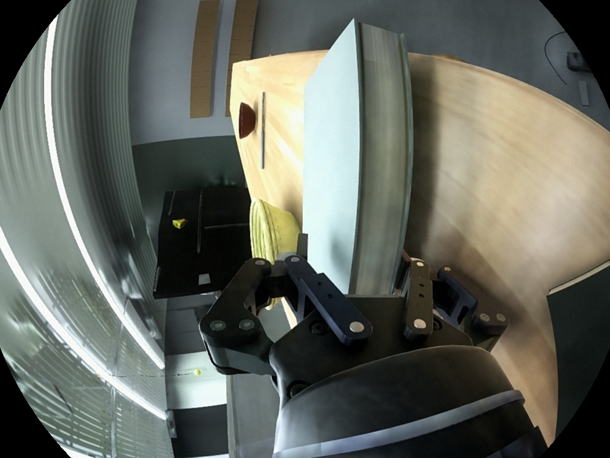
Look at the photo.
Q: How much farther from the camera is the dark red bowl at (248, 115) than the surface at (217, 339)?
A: 60.1 centimetres
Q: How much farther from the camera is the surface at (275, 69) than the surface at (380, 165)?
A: 32.6 centimetres
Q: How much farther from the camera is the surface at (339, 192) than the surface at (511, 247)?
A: 6.0 centimetres
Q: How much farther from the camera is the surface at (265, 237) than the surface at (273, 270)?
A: 21.0 centimetres
